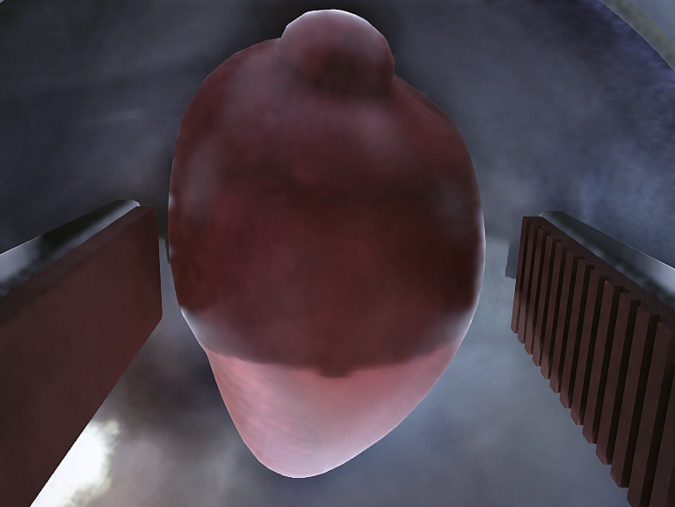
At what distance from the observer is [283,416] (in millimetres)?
94

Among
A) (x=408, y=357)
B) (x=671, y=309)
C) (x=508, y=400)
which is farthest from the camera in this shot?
(x=508, y=400)

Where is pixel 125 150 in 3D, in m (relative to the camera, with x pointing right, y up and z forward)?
(-0.036, 0.018, 0.108)

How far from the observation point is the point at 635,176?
0.095 metres

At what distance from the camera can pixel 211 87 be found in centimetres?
8.1

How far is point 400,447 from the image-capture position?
0.138m

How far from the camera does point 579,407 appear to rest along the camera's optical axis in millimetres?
77

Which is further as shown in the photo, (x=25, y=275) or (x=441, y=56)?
(x=441, y=56)

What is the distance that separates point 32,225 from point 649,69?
3.68 inches

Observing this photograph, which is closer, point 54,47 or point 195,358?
point 54,47

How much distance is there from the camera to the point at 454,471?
13.3 centimetres

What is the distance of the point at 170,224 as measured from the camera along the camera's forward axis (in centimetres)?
8.8

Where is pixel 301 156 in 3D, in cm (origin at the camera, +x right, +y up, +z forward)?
(-0.4, 1.1, 7.3)

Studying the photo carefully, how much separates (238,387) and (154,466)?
0.047 m

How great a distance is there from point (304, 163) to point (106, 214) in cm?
3.5

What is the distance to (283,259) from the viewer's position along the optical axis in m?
0.075

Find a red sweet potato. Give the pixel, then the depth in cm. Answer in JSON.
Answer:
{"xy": [308, 243], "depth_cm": 7.4}

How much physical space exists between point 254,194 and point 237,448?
0.265 feet
